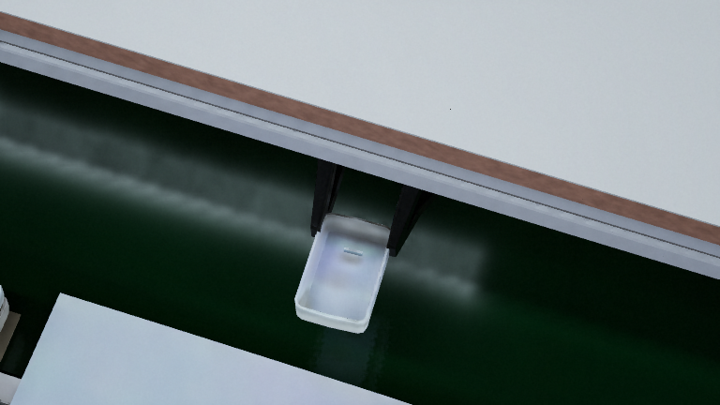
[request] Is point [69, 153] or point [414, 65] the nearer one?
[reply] Point [414, 65]
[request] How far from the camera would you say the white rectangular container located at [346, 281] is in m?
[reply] 1.105 m
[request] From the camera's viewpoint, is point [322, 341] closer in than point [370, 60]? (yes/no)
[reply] No
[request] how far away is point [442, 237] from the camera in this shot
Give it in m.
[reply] 1.174 m
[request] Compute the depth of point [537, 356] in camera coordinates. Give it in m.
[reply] 1.144 m
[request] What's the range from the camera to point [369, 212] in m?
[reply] 1.181 m
